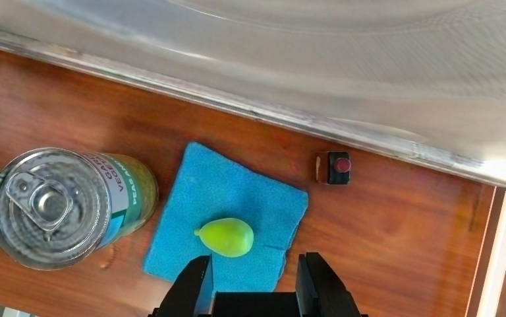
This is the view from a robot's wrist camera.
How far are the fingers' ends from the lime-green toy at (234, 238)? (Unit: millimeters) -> ~33 mm.
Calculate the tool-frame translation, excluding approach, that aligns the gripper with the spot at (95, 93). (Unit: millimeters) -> Left: 133 mm, then up: 96 mm.
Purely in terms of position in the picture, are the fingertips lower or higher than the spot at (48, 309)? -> Higher.
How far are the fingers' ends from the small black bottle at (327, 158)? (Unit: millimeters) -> ~87 mm.
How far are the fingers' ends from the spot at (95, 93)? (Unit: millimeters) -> ~192 mm.
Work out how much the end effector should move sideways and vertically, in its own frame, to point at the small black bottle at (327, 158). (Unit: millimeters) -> Right: 50 mm, then up: 56 mm.
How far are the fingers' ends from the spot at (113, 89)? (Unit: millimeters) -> ~184 mm.
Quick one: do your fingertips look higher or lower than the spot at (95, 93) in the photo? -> Lower.
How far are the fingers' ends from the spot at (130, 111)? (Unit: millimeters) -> ~162 mm.
